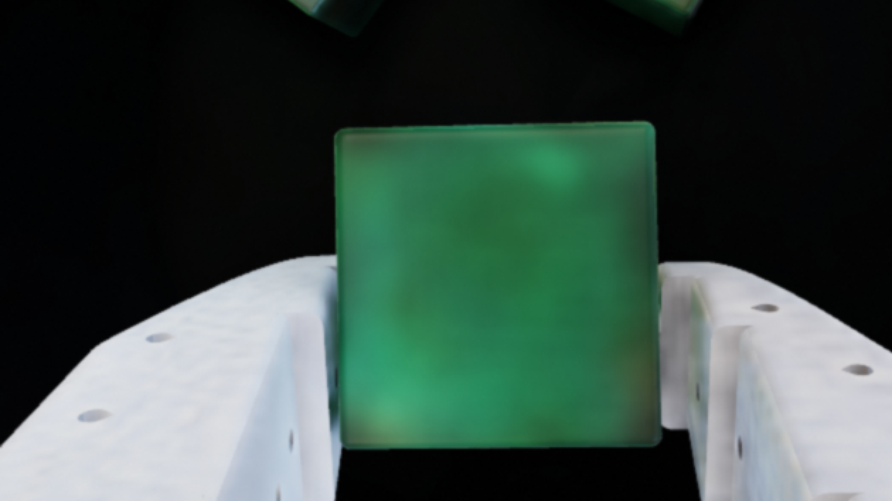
1. How much is the width of the green cube located at 436,268 (centimetres)? Format: JSON
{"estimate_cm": 2.0}
